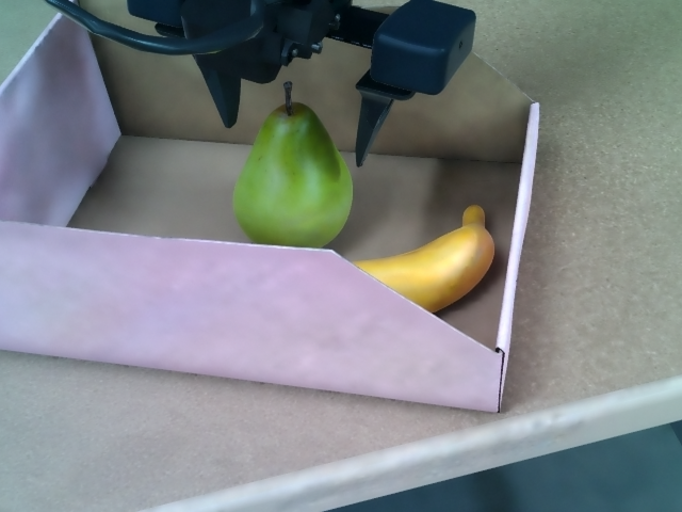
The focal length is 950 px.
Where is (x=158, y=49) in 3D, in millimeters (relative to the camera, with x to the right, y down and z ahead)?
(-67, -76, 352)

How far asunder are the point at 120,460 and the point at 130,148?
10.36 inches

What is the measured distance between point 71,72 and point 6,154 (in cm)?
9.0

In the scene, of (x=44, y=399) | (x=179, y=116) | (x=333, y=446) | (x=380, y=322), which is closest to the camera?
(x=380, y=322)

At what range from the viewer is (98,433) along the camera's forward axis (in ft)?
1.71

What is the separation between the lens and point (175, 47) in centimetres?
35.5

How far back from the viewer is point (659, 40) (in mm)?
728

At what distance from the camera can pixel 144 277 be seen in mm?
482

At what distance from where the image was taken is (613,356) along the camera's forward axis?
0.52 m

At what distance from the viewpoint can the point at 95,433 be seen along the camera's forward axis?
0.52 metres

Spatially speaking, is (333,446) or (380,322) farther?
(333,446)

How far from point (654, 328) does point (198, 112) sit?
339 mm

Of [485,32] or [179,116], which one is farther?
[485,32]

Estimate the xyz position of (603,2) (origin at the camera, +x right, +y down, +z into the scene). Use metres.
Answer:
(0.213, -0.205, 0.772)

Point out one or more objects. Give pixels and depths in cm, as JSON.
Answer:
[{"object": "green pear", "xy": [291, 150], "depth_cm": 55.6}]

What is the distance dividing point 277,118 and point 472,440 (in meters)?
0.21

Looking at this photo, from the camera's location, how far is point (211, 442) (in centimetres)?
51.1

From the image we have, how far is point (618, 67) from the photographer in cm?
70.9
